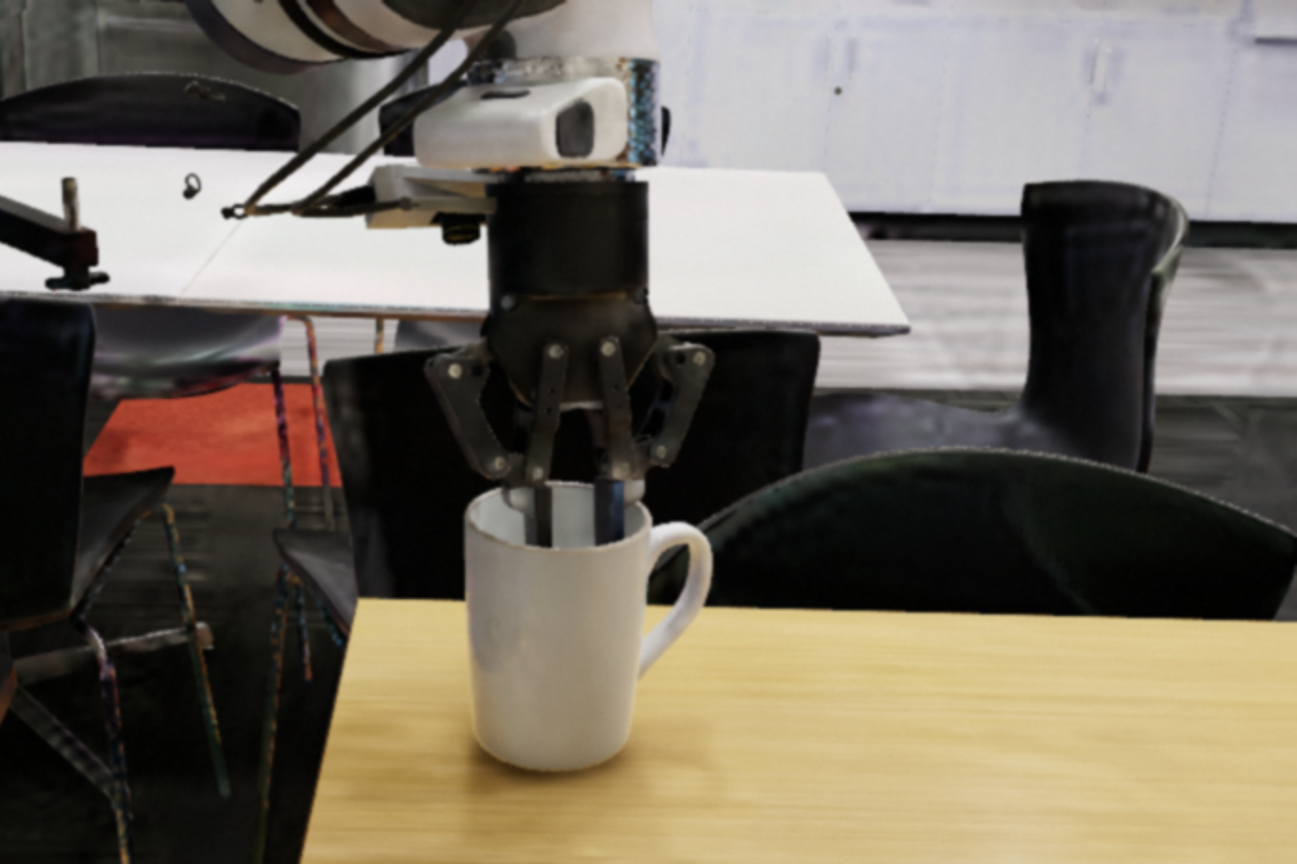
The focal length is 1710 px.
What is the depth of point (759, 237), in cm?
211.3
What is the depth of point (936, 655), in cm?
98.2
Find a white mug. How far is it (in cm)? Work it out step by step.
Pixel: (564, 630)
Opposite edges: (588, 483), (588, 767)
Apparent size = 767 − 483 = 284 px
Physical size ≈ 14.2 cm
Depth = focal length × physical size / apparent size = 1710 × 14.2 / 284 = 85.5 cm
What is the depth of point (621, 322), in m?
0.793
